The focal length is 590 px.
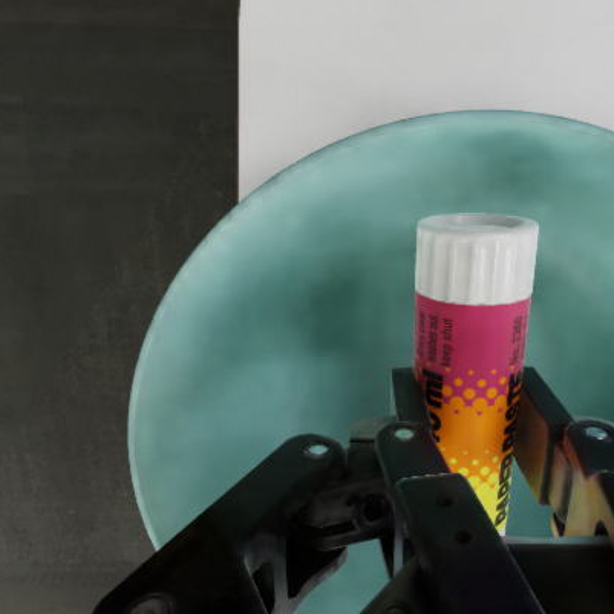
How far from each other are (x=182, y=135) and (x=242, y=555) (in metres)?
0.78

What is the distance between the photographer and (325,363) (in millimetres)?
209

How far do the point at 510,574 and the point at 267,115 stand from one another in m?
0.16

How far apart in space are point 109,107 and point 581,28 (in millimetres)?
734

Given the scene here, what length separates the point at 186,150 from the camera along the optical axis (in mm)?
815

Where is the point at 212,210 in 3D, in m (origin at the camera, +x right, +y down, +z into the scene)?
(-0.128, -0.129, 0.834)

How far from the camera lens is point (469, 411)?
143mm

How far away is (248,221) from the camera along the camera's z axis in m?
0.15

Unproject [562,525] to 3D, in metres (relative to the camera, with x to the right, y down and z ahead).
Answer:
(0.057, 0.049, 0.123)

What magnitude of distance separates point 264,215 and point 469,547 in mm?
100

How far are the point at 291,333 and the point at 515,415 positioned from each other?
0.276 ft

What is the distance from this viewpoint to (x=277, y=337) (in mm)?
203

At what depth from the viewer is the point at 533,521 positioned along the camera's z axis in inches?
8.12

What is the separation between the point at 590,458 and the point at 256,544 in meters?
0.07

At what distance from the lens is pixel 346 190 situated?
172 millimetres

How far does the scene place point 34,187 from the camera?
0.84 m

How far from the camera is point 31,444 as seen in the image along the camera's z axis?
953 millimetres

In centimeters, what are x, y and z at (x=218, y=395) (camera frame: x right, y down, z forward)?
(-2.9, 3.0, 19.3)
